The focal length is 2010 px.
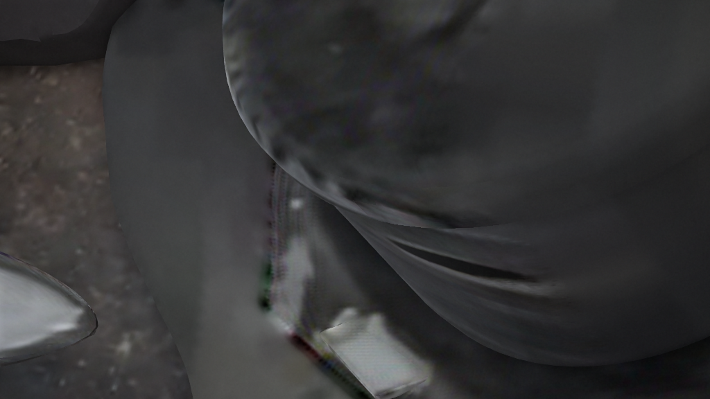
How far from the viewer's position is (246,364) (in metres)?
0.50

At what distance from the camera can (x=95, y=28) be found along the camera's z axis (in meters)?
0.54

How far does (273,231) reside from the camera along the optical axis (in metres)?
0.50

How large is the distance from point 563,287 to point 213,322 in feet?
0.40

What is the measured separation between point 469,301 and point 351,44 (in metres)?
0.08

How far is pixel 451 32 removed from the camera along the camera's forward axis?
14.75 inches

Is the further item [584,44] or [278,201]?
[278,201]

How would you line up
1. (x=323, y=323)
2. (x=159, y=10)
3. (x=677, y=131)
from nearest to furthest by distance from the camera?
(x=677, y=131) → (x=323, y=323) → (x=159, y=10)

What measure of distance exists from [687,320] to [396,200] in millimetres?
105

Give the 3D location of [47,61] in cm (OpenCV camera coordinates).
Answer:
(-8.6, -3.9, 56.6)

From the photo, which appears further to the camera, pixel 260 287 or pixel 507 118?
pixel 260 287

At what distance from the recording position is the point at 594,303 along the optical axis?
1.398 ft

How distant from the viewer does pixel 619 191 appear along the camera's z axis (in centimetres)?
37.3

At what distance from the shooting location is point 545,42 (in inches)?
14.49

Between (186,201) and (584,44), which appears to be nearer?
(584,44)

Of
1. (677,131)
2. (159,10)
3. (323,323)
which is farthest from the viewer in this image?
(159,10)

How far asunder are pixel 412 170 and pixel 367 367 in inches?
5.14

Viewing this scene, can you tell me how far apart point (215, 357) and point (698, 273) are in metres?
0.14

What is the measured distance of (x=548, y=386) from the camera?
0.47 m

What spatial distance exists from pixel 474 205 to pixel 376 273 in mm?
128

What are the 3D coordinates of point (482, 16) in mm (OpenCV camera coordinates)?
(24, -34, 374)

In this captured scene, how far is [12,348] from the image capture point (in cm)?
44.6

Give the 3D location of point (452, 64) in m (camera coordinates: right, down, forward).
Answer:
(0.018, -0.025, 0.371)
